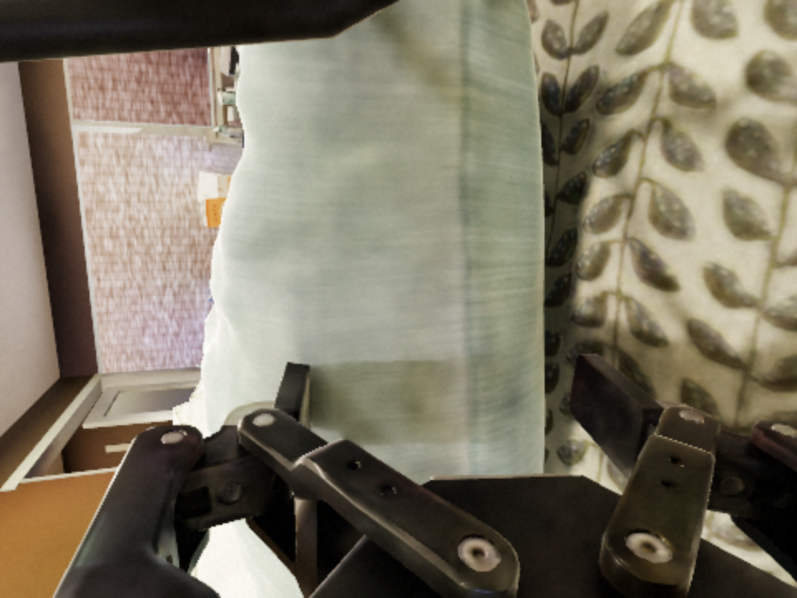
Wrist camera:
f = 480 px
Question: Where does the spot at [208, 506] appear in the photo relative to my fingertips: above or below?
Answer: Below.

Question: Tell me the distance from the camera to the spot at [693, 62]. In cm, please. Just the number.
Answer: 15.6

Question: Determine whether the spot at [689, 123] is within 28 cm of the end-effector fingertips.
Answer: Yes.

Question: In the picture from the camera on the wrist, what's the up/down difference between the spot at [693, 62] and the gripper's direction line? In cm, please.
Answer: 10.0 up

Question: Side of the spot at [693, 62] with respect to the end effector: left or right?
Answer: right

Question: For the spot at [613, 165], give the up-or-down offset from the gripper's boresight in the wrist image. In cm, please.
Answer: 6.8 up

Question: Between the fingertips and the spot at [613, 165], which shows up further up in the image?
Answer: The spot at [613, 165].

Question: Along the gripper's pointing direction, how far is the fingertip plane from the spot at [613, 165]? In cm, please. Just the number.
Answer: 2.5

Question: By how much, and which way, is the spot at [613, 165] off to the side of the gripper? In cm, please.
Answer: 6.8 right

